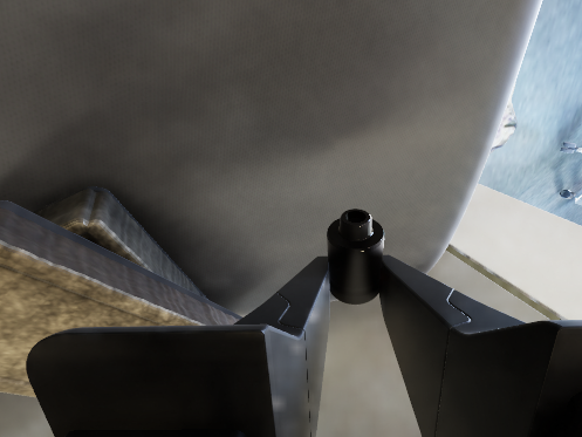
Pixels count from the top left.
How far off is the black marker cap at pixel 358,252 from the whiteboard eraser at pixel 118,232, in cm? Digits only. 9.9
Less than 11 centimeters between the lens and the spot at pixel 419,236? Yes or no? no
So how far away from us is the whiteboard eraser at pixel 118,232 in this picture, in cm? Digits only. 13.1
